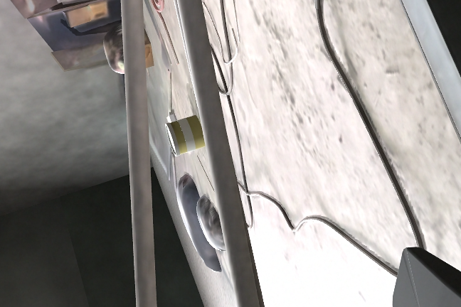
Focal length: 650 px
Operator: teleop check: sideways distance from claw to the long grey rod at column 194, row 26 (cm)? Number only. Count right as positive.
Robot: 0.3
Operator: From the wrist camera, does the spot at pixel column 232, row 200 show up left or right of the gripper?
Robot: right
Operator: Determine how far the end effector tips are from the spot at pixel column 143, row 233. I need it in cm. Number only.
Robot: 3.1
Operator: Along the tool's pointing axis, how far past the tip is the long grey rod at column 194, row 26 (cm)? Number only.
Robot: 3.3
